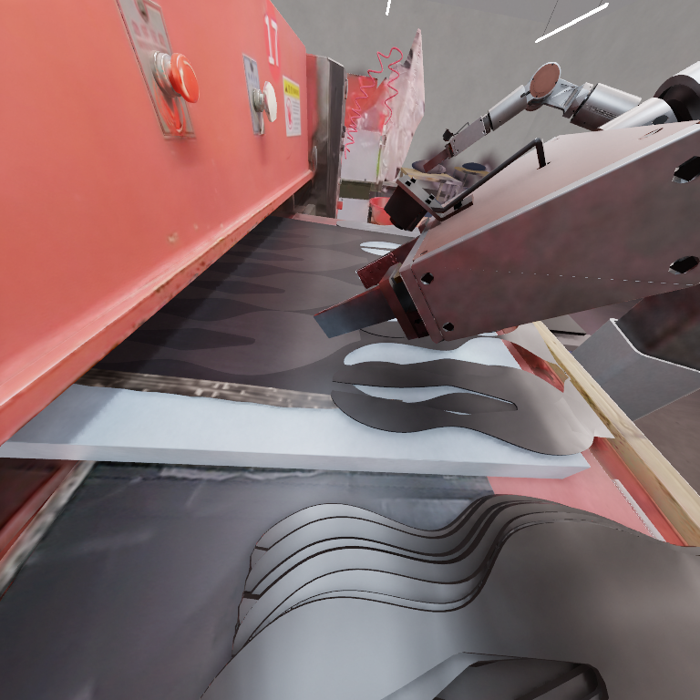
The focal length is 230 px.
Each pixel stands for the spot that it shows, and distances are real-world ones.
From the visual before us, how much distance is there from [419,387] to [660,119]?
22.0cm

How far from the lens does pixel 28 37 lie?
13.5 cm

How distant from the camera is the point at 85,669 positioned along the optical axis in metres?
0.130

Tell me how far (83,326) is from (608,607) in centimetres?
41.5

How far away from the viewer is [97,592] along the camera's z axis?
0.493 feet

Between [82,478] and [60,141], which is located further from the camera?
[82,478]

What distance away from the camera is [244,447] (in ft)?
0.628

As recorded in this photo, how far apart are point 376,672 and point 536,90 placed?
1063mm

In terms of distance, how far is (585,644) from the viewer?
0.130 m

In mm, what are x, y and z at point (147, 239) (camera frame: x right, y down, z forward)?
(-203, -111, 226)

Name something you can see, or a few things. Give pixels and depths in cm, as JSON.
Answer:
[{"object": "sole", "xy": [329, 560], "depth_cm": 15.8}, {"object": "white cutting board", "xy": [303, 437], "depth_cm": 20.4}]

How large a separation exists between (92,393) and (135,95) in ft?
0.886

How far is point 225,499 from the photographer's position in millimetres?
194

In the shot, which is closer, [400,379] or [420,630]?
[420,630]

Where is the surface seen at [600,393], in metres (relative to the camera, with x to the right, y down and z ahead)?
(0.349, 0.060, 0.314)

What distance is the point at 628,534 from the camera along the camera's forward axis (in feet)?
0.563

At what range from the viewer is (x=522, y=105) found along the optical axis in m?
0.597

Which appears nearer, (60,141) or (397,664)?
(397,664)
